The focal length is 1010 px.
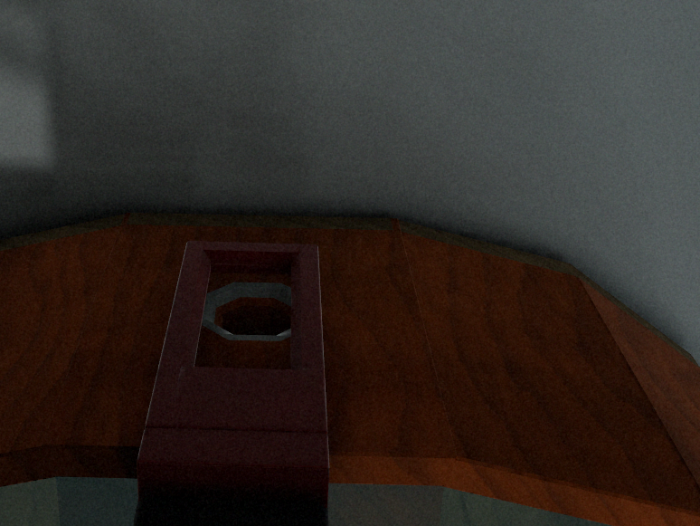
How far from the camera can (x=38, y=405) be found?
0.350 ft

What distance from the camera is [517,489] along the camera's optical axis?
104 mm

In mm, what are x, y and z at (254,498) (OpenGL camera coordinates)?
(-8, -20, -84)

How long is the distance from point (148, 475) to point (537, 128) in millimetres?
91

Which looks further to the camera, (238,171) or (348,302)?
(238,171)

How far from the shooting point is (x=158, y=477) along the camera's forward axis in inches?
3.27

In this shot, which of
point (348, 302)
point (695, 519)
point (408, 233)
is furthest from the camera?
point (408, 233)

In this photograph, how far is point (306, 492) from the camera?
8.4 centimetres

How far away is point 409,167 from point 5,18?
0.063 meters

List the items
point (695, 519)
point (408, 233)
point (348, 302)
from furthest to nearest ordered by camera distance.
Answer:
point (408, 233)
point (348, 302)
point (695, 519)

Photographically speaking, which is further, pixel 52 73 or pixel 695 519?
pixel 52 73

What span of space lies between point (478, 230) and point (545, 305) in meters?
0.021

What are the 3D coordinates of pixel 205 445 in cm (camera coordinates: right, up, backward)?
(-1.2, -1.5, -8.5)

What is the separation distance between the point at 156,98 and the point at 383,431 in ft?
0.220

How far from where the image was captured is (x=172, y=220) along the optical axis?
15.0 cm

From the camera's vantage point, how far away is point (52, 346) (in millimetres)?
118

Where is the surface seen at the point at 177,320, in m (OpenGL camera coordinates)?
(-0.018, -0.006, -0.103)

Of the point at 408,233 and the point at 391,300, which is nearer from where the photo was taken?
the point at 391,300

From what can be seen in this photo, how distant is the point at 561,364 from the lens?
0.128 metres

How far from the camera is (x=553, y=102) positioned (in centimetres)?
15.1

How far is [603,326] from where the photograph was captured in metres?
0.142

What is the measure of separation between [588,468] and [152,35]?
0.083 m
